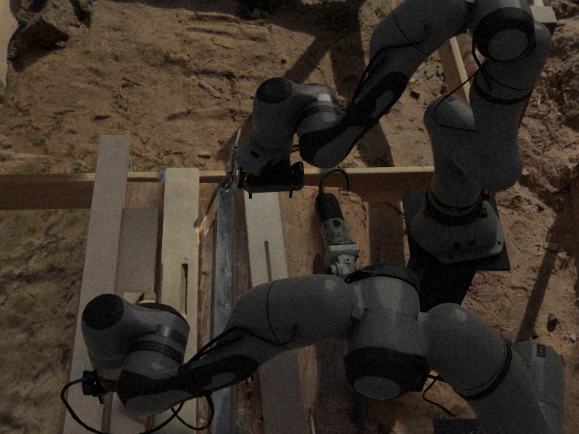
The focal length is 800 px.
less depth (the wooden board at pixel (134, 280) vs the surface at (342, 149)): surface at (342, 149)
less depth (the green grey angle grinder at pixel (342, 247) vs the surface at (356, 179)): green grey angle grinder at pixel (342, 247)
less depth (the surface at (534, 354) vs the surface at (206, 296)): surface at (534, 354)
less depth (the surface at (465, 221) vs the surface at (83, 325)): surface at (83, 325)
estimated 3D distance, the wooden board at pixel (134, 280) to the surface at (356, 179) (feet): 3.4
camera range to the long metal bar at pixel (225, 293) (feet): 6.0
